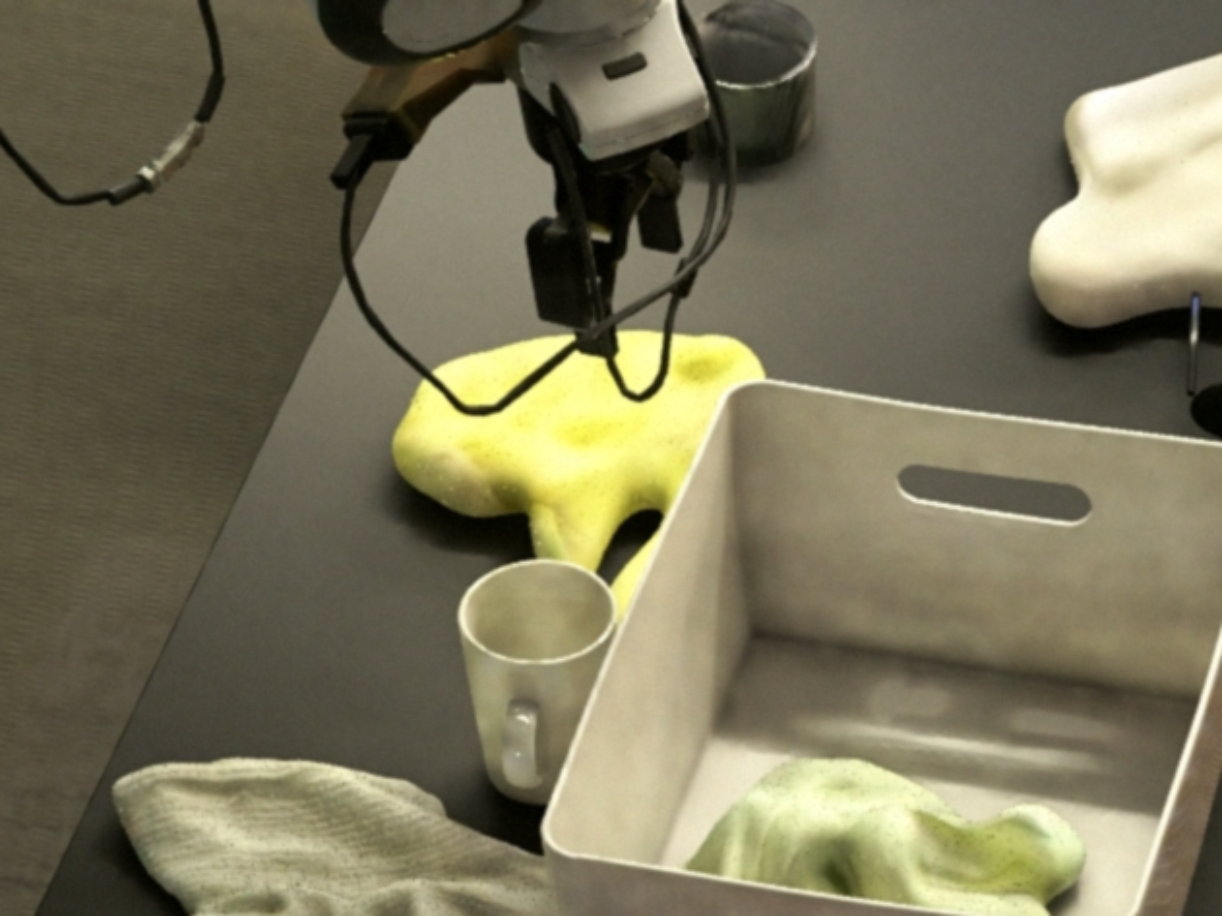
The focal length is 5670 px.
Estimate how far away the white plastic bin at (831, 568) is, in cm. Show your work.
Actual size ≈ 31.3 cm
Opposite edges: (585, 707), (1210, 812)
Size in pixels = √((1210 - 585)² + (812 - 707)²) = 634 px
Depth = focal length · actual size / size in pixels = 5670 · 31.3 / 634 = 279.9 cm
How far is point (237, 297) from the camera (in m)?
4.498
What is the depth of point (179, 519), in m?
4.288
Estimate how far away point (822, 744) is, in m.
2.981
